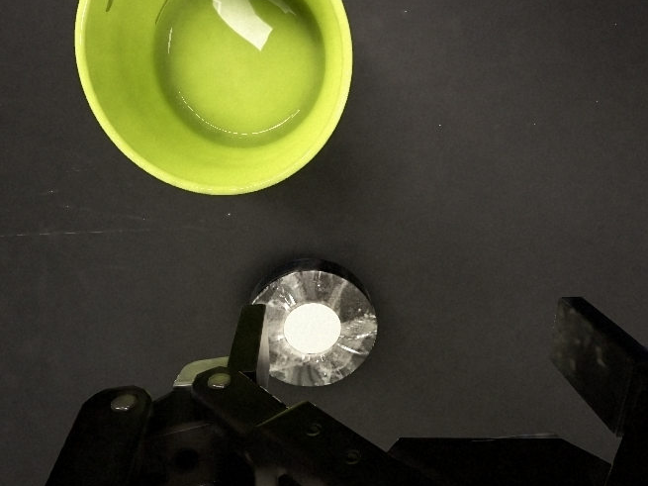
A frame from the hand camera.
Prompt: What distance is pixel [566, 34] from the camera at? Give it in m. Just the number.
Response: 0.258

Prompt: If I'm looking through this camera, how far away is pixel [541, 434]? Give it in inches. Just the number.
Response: 3.9

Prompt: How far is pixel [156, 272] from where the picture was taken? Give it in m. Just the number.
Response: 0.286

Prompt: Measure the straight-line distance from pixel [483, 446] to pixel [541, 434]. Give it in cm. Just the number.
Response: 1.4

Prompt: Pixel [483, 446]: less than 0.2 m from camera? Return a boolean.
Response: true

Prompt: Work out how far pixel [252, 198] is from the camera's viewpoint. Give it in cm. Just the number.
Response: 27.6

